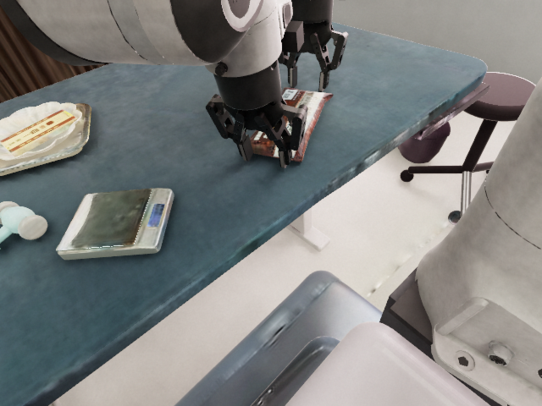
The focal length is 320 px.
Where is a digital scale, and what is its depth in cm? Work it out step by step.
Location: (92, 229)
Edge pixels: (67, 227), (168, 219)
Span in the image = sqrt((168 - 67)^2 + (227 - 219)^2) = 101 px
Real span: about 13.0 cm
Depth = focal length * real span / span in the image = 320 * 13.0 / 101 = 41.2 cm
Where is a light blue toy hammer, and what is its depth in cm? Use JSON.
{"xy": [24, 221], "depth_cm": 40.6}
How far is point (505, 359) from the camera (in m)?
0.243
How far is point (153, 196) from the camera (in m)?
0.444
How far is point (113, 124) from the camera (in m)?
0.617
